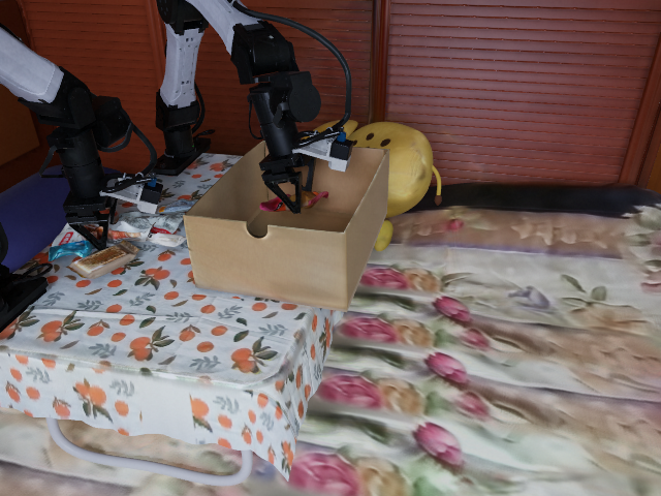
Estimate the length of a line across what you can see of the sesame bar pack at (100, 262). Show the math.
True size ≈ 10.0 cm
Endpoints: (76, 273), (136, 247)
Apparent size = √((136 − 76)² + (273 − 247)²) = 65 px
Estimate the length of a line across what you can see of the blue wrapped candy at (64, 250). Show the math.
True size ≈ 6.9 cm
Endpoints: (48, 252), (91, 248)
Apparent size = √((91 − 48)² + (252 − 248)²) = 43 px
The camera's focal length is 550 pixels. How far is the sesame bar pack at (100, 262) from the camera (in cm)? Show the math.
Depth = focal length × true size / apparent size = 550 × 10.0 / 65 = 84.6 cm
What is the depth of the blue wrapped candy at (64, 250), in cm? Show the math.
Depth = focal length × true size / apparent size = 550 × 6.9 / 43 = 88.3 cm
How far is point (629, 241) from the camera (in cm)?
136.0
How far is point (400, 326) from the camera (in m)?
1.19
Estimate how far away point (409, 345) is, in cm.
112.9
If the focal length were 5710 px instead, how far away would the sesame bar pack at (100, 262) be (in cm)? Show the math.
Depth = focal length × true size / apparent size = 5710 × 10.0 / 65 = 878.5 cm
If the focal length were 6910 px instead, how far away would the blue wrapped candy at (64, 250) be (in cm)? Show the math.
Depth = focal length × true size / apparent size = 6910 × 6.9 / 43 = 1108.8 cm
